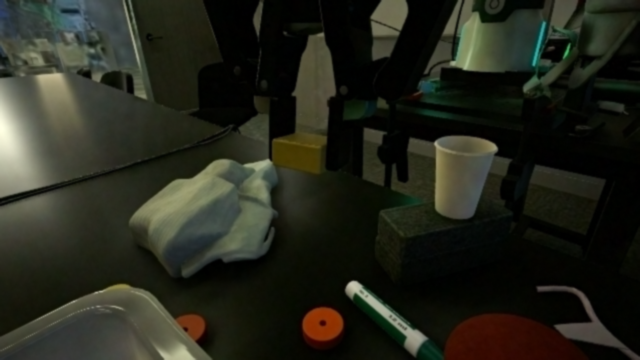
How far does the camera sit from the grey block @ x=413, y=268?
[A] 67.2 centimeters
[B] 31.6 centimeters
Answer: [B] 31.6 centimeters
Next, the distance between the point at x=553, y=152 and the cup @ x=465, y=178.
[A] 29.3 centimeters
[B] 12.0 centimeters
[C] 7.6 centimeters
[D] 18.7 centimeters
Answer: [A] 29.3 centimeters
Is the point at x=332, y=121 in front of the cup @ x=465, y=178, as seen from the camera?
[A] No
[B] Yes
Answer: [B] Yes
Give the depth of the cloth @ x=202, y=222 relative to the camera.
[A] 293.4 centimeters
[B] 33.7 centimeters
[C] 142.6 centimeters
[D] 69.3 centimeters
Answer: [B] 33.7 centimeters
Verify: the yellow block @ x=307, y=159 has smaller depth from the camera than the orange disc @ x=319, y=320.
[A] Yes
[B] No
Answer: [A] Yes
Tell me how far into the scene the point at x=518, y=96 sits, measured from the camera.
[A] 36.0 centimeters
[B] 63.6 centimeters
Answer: [B] 63.6 centimeters
